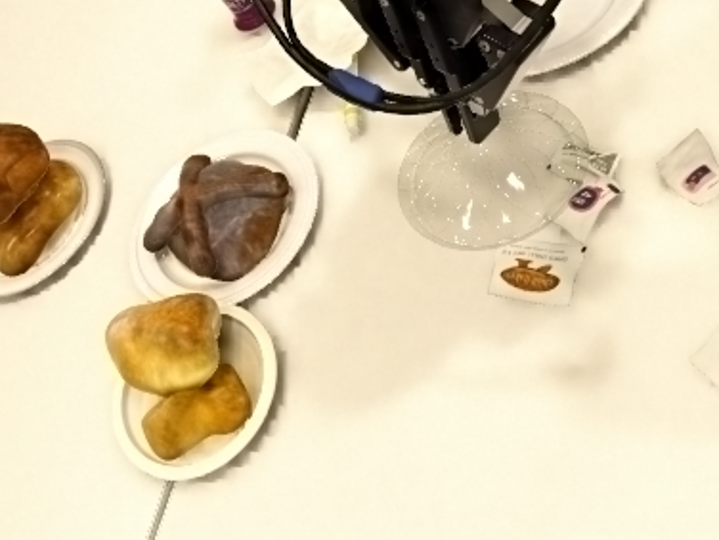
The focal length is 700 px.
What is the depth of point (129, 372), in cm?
51.5
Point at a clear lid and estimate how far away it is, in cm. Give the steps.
Position in the image: (555, 157)
Edge pixels: (399, 205), (588, 142)
Apparent size = √((588 - 399)² + (205 - 142)²) = 199 px
Actual size ≈ 12.3 cm
Depth = focal length × actual size / apparent size = 700 × 12.3 / 199 = 43.3 cm
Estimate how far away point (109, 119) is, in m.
0.749
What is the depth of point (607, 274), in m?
0.482
